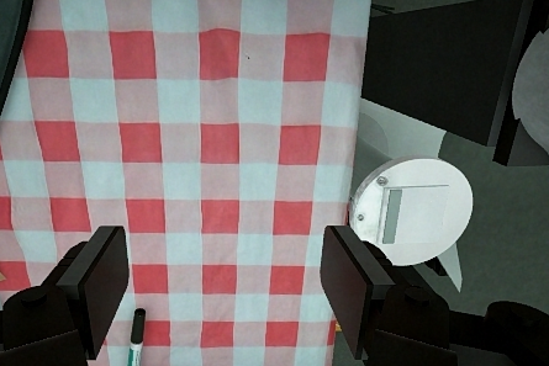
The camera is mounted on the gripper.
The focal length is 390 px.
> From the wrist camera, does the surface at 548,137 show up left or right of the gripper?
Right.
> How far should the end effector advance along its axis to be level with the surface at 548,137?
24.4 centimetres.
> How far is the surface at 198,226 beyond where the jaws currently end, along the gripper axis?
28.2 centimetres.
> How far apart sideways are the gripper tips and the surface at 198,226, and in what direction?
2.8 centimetres left.
